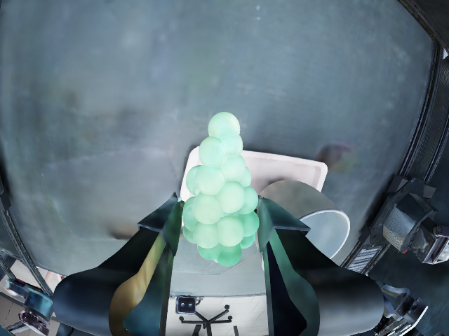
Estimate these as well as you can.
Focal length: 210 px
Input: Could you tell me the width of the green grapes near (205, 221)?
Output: From the image, the width of the green grapes near (205, 221) is estimated at 1.3 inches.
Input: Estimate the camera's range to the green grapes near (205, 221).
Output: Judging by eye, the green grapes near (205, 221) are 3.4 inches from the camera.
